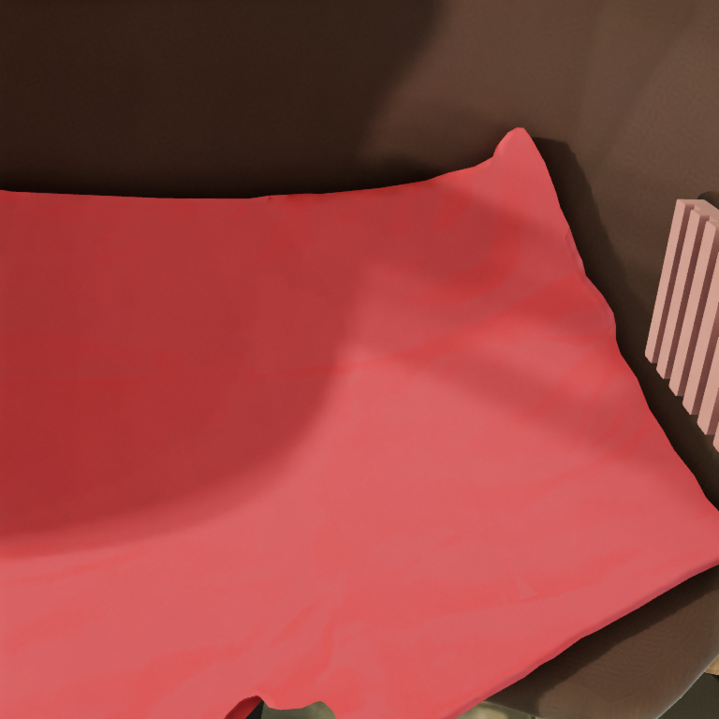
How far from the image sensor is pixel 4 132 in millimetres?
299

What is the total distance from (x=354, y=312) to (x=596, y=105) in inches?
4.68

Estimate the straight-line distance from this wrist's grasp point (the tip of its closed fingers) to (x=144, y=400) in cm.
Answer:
19.5

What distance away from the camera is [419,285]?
295 mm

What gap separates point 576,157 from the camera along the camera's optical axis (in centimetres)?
30.8

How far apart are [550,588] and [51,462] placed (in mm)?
178

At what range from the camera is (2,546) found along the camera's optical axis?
0.934 feet

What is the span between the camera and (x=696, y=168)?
31.0 centimetres

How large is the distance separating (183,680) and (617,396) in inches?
7.07

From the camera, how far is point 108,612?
0.285 metres

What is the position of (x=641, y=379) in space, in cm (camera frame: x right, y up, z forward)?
(10.3, -0.7, 30.5)

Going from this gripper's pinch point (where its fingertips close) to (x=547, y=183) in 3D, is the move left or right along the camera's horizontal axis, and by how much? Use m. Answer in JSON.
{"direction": "right", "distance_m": 0.072}

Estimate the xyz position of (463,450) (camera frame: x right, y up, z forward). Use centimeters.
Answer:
(3.6, -3.2, 29.3)

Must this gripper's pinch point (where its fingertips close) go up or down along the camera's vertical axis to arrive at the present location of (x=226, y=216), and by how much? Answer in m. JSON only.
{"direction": "up", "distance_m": 0.034}

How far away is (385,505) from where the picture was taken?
291mm

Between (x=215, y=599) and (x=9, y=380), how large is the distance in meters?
0.103

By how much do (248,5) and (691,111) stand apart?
0.167 meters

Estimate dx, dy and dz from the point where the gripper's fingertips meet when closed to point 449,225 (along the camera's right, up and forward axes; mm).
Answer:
(37, 31, 188)

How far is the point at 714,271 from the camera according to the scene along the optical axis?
0.276 feet

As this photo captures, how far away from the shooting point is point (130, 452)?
0.288 metres

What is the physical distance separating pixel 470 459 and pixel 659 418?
0.072 metres

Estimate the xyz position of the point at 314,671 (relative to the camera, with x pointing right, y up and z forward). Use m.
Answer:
(-0.016, -0.107, 0.287)
